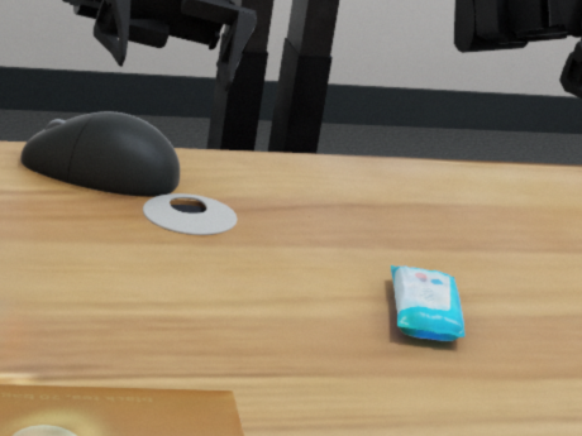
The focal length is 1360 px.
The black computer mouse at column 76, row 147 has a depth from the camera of 100.3 cm.
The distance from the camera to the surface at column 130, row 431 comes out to 59.0 cm.
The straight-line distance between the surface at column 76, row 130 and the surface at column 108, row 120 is 2.5 cm.
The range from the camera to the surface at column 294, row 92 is 192.9 cm.
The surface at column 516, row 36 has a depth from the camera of 170.5 cm.
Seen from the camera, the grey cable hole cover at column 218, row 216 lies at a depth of 99.2 cm.
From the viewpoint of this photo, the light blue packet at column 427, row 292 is 88.7 cm away.
